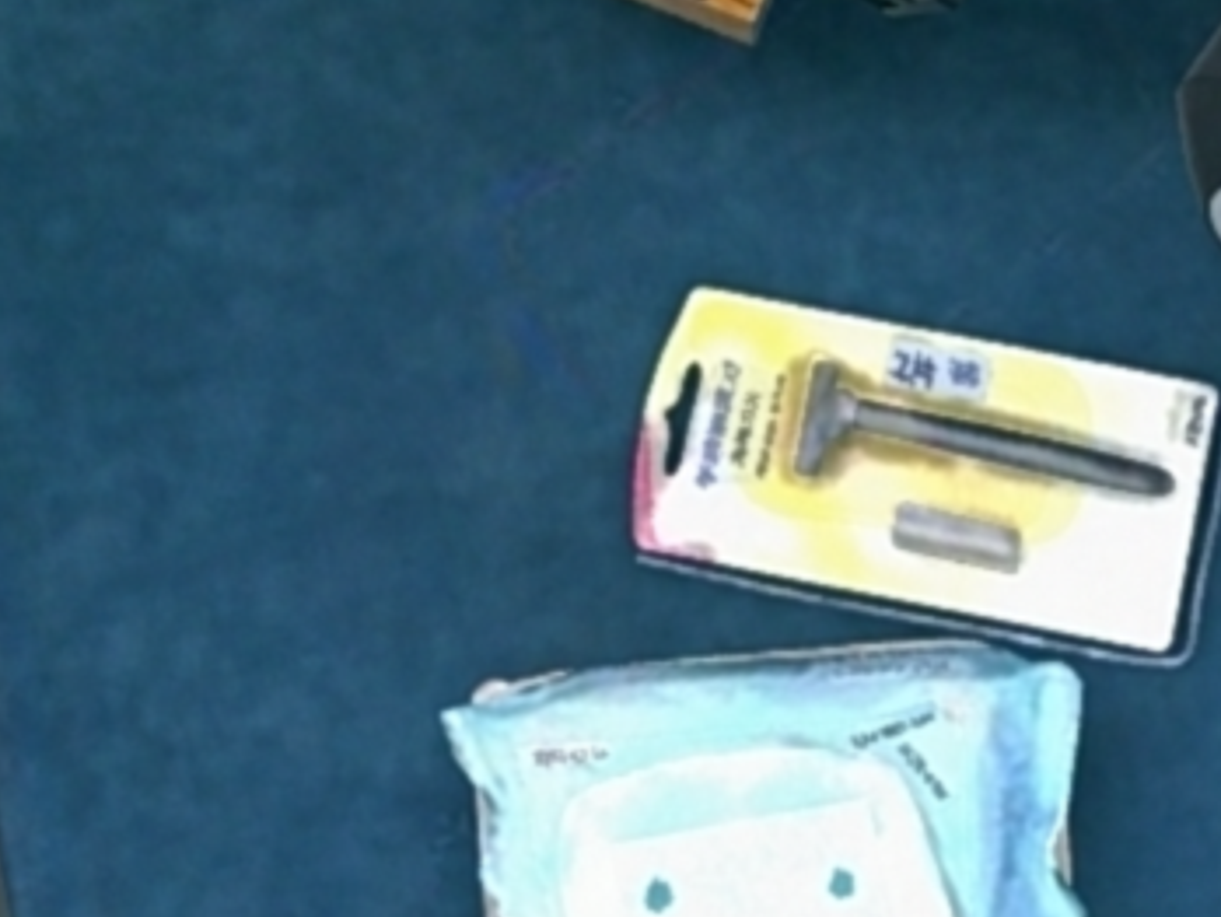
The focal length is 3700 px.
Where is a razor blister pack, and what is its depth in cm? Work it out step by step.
Pixel: (841, 463)
Edge pixels: (644, 414), (1192, 519)
Apparent size = √((1192 - 644)² + (519 - 414)²) = 558 px
Real size ≈ 18.9 cm
Distance = focal length · real size / apparent size = 3700 · 18.9 / 558 = 125.3 cm
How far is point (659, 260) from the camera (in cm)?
126.2
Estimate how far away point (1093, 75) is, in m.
1.274
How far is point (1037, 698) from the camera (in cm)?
118.2
